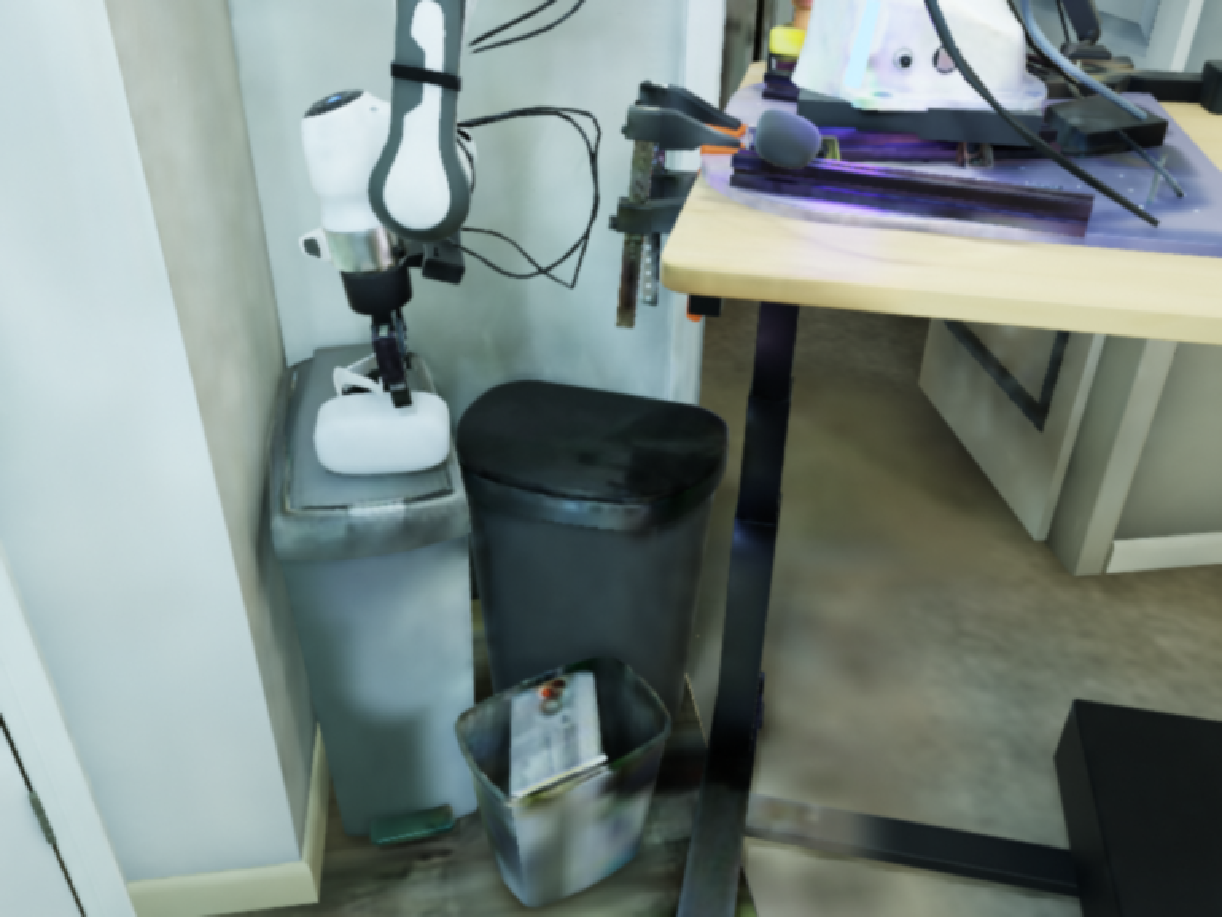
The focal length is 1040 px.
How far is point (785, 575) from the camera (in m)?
2.124
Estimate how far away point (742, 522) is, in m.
1.366
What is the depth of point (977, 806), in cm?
163.8
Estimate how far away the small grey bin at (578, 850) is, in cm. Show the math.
Physical span ≈ 30.8 cm
Edge pixels: (536, 676), (614, 870)
Apparent span = √((614 − 536)² + (870 − 676)²) = 209 px
Depth = focal length × physical span ÷ apparent span = 1040 × 30.8 ÷ 209 = 153.3 cm
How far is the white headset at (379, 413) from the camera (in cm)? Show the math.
Physical span ≈ 15.9 cm
Edge pixels: (318, 413), (448, 413)
Apparent span = 448 − 318 = 130 px
Depth = focal length × physical span ÷ apparent span = 1040 × 15.9 ÷ 130 = 127.2 cm
